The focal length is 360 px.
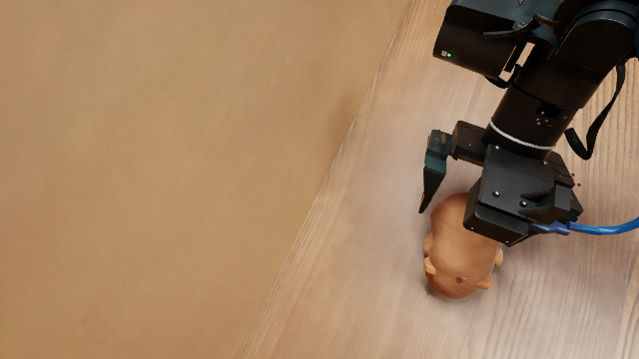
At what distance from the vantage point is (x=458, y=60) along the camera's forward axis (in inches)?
11.92

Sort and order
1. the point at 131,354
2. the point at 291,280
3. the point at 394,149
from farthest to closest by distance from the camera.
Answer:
the point at 394,149 → the point at 291,280 → the point at 131,354

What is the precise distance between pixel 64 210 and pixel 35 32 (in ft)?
0.367

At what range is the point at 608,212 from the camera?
39.4cm

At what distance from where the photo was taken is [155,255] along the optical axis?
0.313 meters

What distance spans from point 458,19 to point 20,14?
0.288 meters

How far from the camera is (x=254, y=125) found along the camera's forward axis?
14.86 inches

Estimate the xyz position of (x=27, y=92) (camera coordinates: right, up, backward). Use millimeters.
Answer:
(-169, 51, -207)

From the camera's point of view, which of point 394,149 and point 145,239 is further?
point 394,149

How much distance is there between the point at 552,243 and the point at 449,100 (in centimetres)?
24.0

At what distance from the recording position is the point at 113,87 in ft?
0.809

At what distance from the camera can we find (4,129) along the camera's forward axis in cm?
20.2

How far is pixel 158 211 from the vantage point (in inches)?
11.96

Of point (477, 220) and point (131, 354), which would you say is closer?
point (477, 220)

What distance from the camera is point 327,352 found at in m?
0.429

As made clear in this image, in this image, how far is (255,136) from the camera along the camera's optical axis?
383 mm

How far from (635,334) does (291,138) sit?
0.404 metres

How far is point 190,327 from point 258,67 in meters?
0.279

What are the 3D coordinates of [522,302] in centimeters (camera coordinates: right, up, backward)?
(21.9, -13.3, -38.4)

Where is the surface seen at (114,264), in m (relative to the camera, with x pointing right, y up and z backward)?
(-0.162, -0.067, -0.282)

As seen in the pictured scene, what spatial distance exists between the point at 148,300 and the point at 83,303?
0.191 ft

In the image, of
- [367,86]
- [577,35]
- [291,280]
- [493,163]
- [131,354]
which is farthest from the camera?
[367,86]
